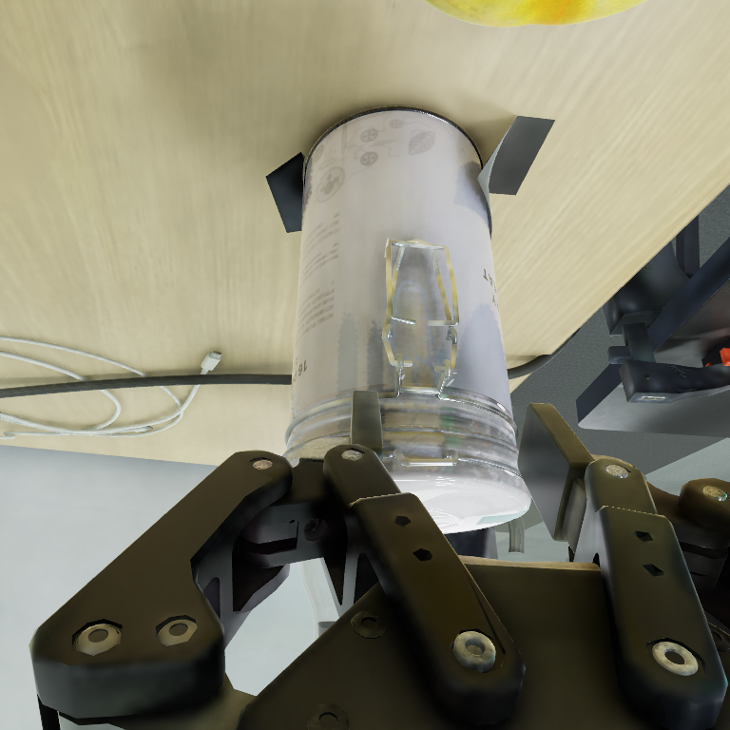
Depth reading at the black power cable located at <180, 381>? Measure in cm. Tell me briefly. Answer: 49.8 cm or so.
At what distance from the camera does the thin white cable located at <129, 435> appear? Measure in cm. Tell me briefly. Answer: 64.6 cm from the camera.
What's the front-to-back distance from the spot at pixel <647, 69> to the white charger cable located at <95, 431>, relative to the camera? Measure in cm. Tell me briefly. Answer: Roughly 38.1 cm.
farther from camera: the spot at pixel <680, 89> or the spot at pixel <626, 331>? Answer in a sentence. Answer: It's the spot at pixel <626, 331>.
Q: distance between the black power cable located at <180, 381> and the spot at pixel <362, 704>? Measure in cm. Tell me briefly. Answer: Straight line: 45.6 cm.
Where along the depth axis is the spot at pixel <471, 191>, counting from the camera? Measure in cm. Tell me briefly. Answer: 25.4 cm, roughly.
